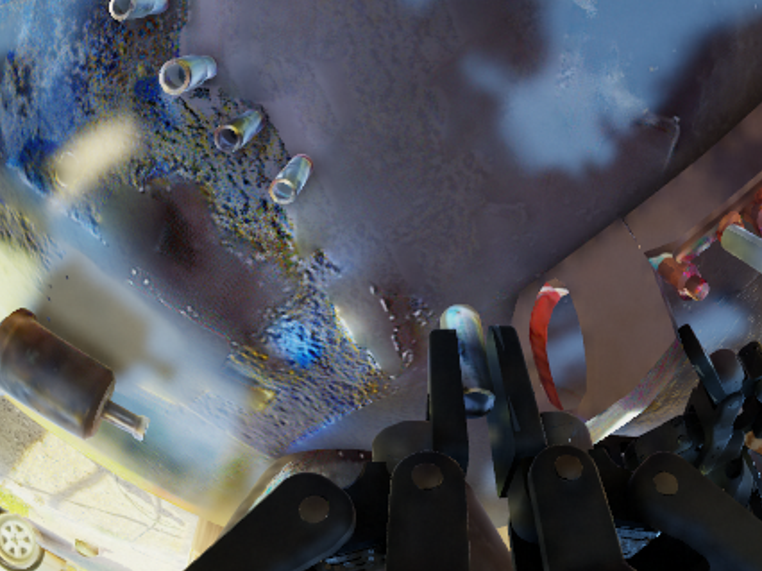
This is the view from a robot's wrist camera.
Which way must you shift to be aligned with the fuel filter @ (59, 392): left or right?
For the fuel filter @ (59, 392), it's left.
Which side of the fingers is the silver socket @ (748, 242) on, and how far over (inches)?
5 in to the right or so.
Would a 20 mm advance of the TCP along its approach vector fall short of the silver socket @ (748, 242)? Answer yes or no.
yes
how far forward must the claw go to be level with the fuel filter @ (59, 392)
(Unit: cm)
Close to 7 cm.
